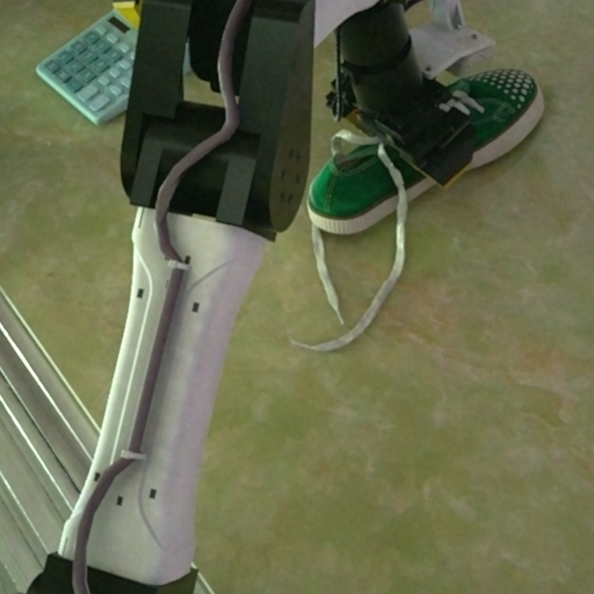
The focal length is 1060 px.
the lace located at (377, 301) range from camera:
87.6 cm
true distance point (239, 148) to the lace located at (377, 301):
34.2 cm
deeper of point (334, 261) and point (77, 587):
Point (334, 261)
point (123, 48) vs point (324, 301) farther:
Point (123, 48)
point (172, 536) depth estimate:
56.8 cm
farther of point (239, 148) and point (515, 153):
Point (515, 153)
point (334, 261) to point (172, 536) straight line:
39.2 cm
